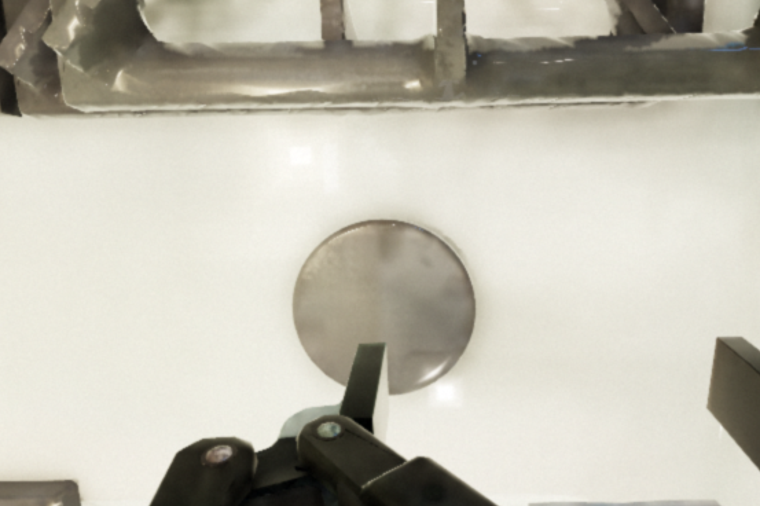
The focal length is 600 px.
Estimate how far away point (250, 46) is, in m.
0.17
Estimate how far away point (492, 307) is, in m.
0.22
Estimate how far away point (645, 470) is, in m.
0.24
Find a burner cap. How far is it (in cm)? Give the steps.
Position in the image: (340, 303)
Opposite edges: (294, 288), (475, 322)
Apparent size = √((475 - 294)² + (322 - 288)²) = 184 px
Real size ≈ 6.6 cm
Distance from the camera = focal length × real size / apparent size = 600 × 6.6 / 184 = 21.5 cm
